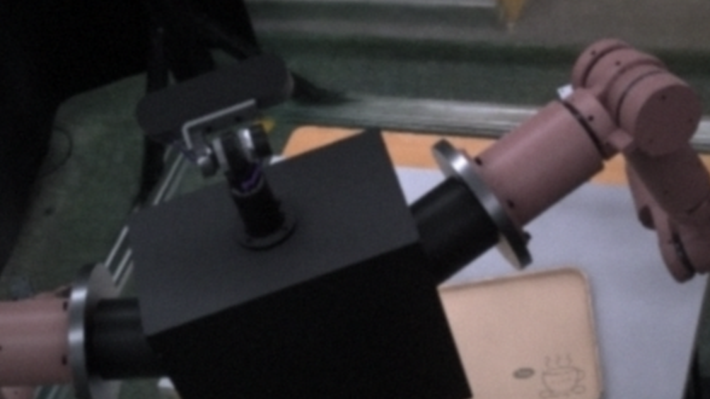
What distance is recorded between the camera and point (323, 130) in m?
2.609

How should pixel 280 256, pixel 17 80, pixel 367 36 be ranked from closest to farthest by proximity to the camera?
pixel 280 256 → pixel 17 80 → pixel 367 36

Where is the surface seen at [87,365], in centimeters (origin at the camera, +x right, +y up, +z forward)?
(-27.7, -17.3, 149.7)

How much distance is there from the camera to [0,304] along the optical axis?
1564mm

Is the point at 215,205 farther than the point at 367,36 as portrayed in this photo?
No

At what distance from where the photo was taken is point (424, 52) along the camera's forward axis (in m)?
3.599

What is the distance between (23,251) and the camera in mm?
3476

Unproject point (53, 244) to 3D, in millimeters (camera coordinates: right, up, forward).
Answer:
(-725, -109, 3465)

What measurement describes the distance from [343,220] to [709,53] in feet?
6.860

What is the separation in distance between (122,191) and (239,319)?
2.145m

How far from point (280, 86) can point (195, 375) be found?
0.319m

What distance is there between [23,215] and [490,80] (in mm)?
1200

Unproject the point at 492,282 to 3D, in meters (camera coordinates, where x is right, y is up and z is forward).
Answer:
(0.214, -0.129, 2.231)

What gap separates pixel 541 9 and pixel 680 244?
6.254 ft

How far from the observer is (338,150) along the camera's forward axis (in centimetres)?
153.4

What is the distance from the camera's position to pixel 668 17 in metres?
3.465

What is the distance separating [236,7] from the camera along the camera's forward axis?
351.3 cm

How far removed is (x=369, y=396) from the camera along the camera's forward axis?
5.155 feet

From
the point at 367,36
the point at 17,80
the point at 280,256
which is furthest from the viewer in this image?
the point at 367,36

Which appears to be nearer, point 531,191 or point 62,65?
point 531,191

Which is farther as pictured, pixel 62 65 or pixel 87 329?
pixel 62 65

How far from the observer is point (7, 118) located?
11.125 ft

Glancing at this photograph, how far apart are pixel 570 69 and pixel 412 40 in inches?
17.33
